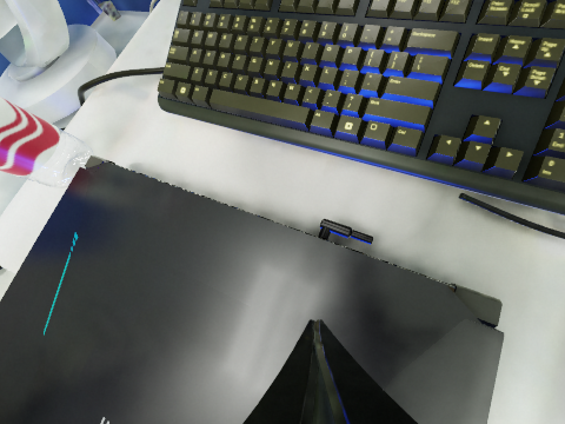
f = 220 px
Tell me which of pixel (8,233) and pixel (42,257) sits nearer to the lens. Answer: Pixel (42,257).
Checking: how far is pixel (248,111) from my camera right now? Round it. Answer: About 0.21 meters.
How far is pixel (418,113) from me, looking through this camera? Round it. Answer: About 0.15 meters.
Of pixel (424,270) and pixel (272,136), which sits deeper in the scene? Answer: Pixel (272,136).
